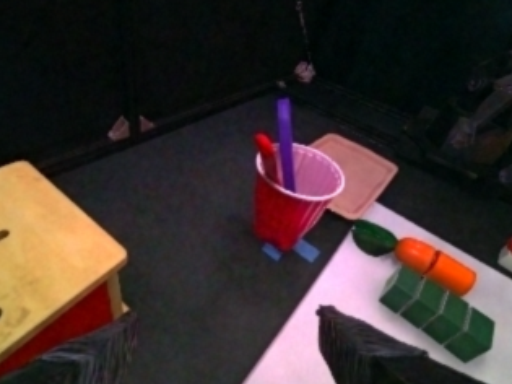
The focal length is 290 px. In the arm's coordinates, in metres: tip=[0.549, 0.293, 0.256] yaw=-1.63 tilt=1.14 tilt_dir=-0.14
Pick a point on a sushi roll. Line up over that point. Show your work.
Sushi roll: pixel (480, 331)
Going straight down, the gripper lands: below the image
Error right in the image ≈ 0.267 m
Error up in the image ≈ 0.077 m
Image right, in the arm's axes = (cos(yaw), sin(yaw)) = (cos(-1.63), sin(-1.63)) = (-0.059, -0.998)
Image up, in the arm's axes = (-sin(yaw), cos(yaw)) = (0.998, -0.059)
Move = error right × image right + error up × image up = 0.267 × (-0.059, -0.998) + 0.077 × (0.998, -0.059) = (0.061, -0.271) m
New position = tip + move = (0.549, 0.293) + (0.061, -0.271) = (0.610, 0.022) m
Distance to move = √(0.061² + (-0.271)²) = 0.278 m
Lined up already (within 0.02 m)? 0.278 ≥ 0.02, so no
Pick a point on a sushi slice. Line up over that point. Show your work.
Sushi slice: pixel (425, 293)
Going straight down, the gripper lands: below the image
Error right in the image ≈ 0.230 m
Error up in the image ≈ 0.112 m
Image right, in the arm's axes = (cos(yaw), sin(yaw)) = (cos(-1.63), sin(-1.63)) = (-0.059, -0.998)
Image up, in the arm's axes = (-sin(yaw), cos(yaw)) = (0.998, -0.059)
Move = error right × image right + error up × image up = 0.230 × (-0.059, -0.998) + 0.112 × (0.998, -0.059) = (0.098, -0.236) m
New position = tip + move = (0.549, 0.293) + (0.098, -0.236) = (0.647, 0.057) m
Distance to move = √(0.098² + (-0.236)²) = 0.256 m
Lined up already (within 0.02 m)? 0.256 ≥ 0.02, so no
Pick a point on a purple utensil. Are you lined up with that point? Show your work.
Purple utensil: pixel (285, 129)
Going straight down, the gripper lands: below the image
Error right in the image ≈ 0.075 m
Error up in the image ≈ 0.244 m
Image right, in the arm's axes = (cos(yaw), sin(yaw)) = (cos(-1.63), sin(-1.63)) = (-0.059, -0.998)
Image up, in the arm's axes = (-sin(yaw), cos(yaw)) = (0.998, -0.059)
Move = error right × image right + error up × image up = 0.075 × (-0.059, -0.998) + 0.244 × (0.998, -0.059) = (0.239, -0.089) m
New position = tip + move = (0.549, 0.293) + (0.239, -0.089) = (0.788, 0.204) m
Distance to move = √(0.239² + (-0.089)²) = 0.255 m
Lined up (within 0.02 m)? 0.255 ≥ 0.02, so no
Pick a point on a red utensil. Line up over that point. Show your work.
Red utensil: pixel (265, 147)
Going straight down, the gripper lands: below the image
Error right in the image ≈ 0.035 m
Error up in the image ≈ 0.150 m
Image right, in the arm's axes = (cos(yaw), sin(yaw)) = (cos(-1.63), sin(-1.63)) = (-0.059, -0.998)
Image up, in the arm's axes = (-sin(yaw), cos(yaw)) = (0.998, -0.059)
Move = error right × image right + error up × image up = 0.035 × (-0.059, -0.998) + 0.150 × (0.998, -0.059) = (0.148, -0.044) m
New position = tip + move = (0.549, 0.293) + (0.148, -0.044) = (0.697, 0.249) m
Distance to move = √(0.148² + (-0.044)²) = 0.154 m
Lined up already (within 0.02 m)? 0.154 ≥ 0.02, so no
